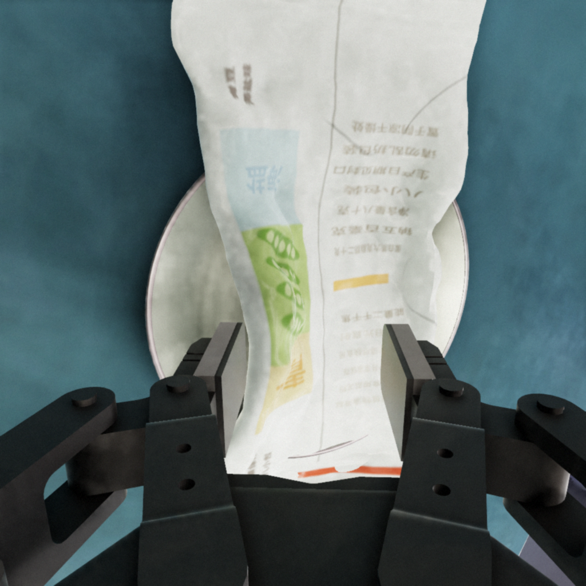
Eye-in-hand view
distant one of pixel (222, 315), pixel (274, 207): Pixel (222, 315).
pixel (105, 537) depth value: 21.0 cm.
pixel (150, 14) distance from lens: 16.4 cm.
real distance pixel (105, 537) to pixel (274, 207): 14.8 cm.
